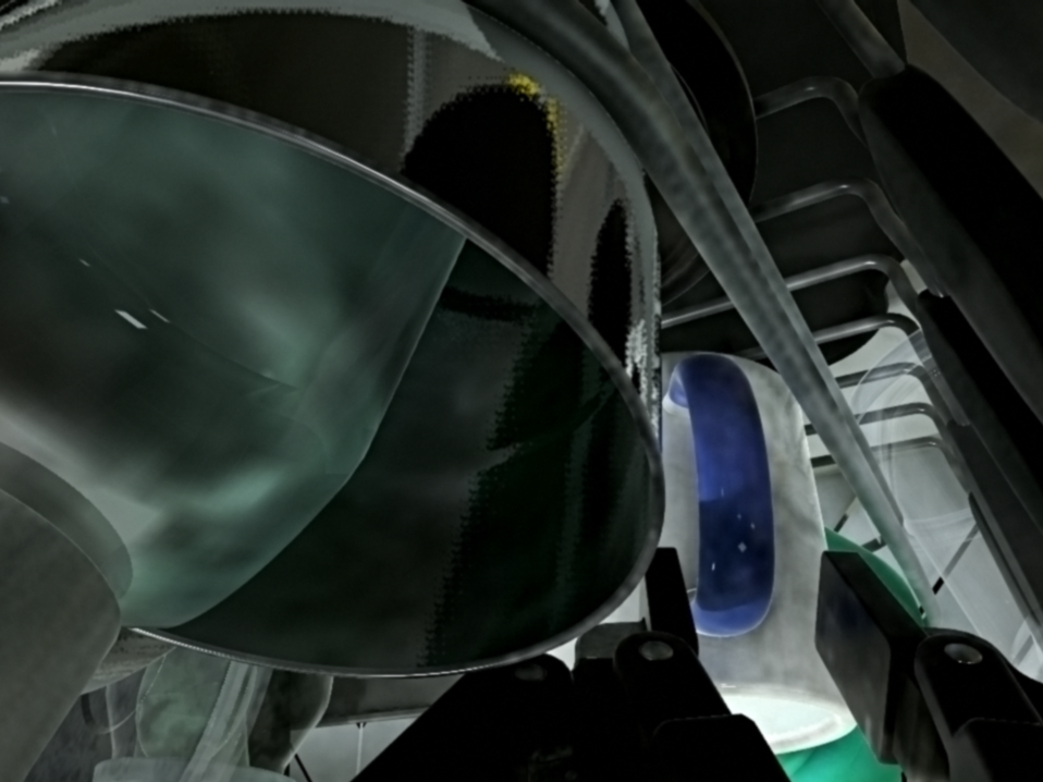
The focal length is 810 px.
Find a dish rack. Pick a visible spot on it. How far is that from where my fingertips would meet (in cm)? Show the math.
Where the fingertips would meet: at (741, 592), depth ≈ 16.4 cm
Dish rack: at (1004, 307), depth ≈ 9.5 cm
Ahead = object depth − fingertip depth = 9.5 − 16.4 = -6.9 cm
Right of the fingertips ≈ 1.6 cm
Down from the fingertips ≈ -5.0 cm
Total distance = √(ahead² + right² + down²) = √((-6.9)² + 1.6² + (-5.0)²) = 8.7 cm
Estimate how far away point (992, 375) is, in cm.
14.2
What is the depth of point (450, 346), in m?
0.122
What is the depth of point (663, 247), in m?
0.171
